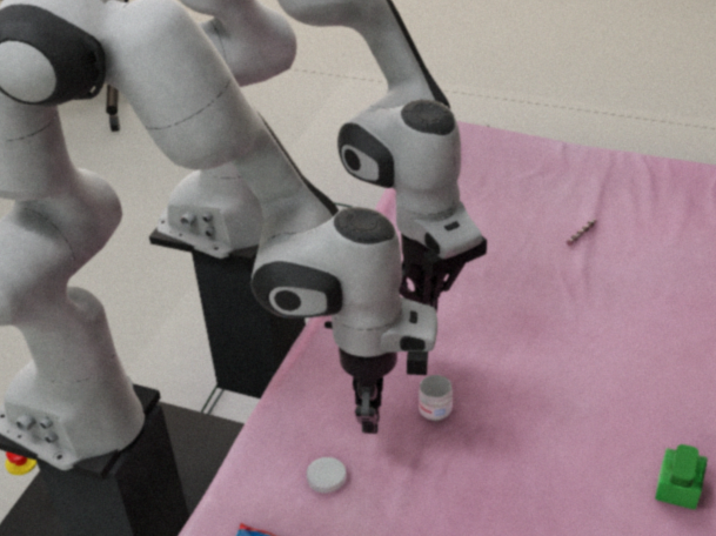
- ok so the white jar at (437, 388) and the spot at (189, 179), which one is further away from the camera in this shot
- The spot at (189, 179) is farther.
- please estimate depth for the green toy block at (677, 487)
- Approximately 4.5 ft.
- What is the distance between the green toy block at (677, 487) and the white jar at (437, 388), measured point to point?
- I get 1.2 ft.
